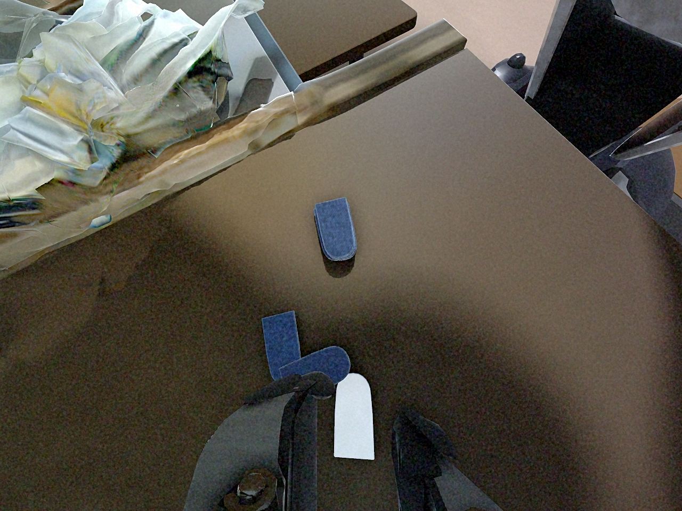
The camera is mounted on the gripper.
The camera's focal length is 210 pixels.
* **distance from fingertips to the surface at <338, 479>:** 1.5 inches
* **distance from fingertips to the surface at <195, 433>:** 3.6 inches
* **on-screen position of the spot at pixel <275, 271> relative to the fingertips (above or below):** above
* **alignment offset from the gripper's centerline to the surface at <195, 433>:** left 3.3 inches and down 0.7 inches
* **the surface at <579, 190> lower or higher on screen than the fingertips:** higher
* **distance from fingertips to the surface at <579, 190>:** 7.1 inches
